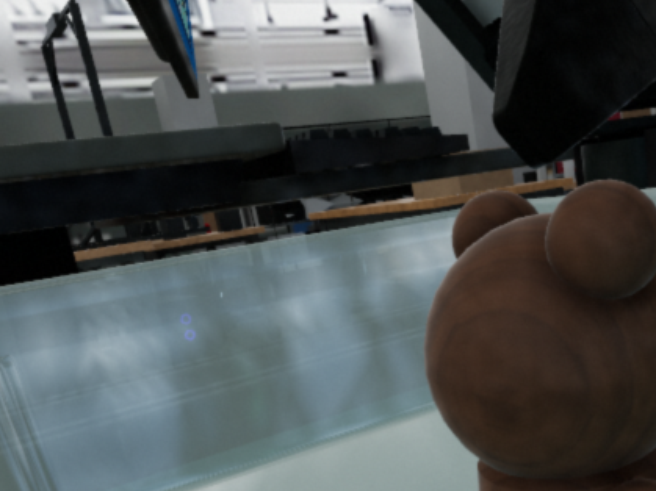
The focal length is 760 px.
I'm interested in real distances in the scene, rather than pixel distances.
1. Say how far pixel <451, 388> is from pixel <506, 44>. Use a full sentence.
The distance separating pixel <451, 388> and pixel <506, 44> is roughly 2.8 inches.
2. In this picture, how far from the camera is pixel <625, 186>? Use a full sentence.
As far as I can tell, pixel <625, 186> is 2.8 inches from the camera.
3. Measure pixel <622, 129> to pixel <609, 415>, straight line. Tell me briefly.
Straight-line distance, pixel <622, 129> to pixel <609, 415>: 13.5 inches.
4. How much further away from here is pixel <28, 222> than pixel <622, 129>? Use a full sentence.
The camera's distance to pixel <28, 222> is greater than its distance to pixel <622, 129> by 10.2 inches.
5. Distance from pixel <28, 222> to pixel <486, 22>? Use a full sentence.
Pixel <486, 22> and pixel <28, 222> are 19.8 inches apart.
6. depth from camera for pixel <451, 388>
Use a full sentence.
The camera depth at pixel <451, 388> is 3.1 inches.
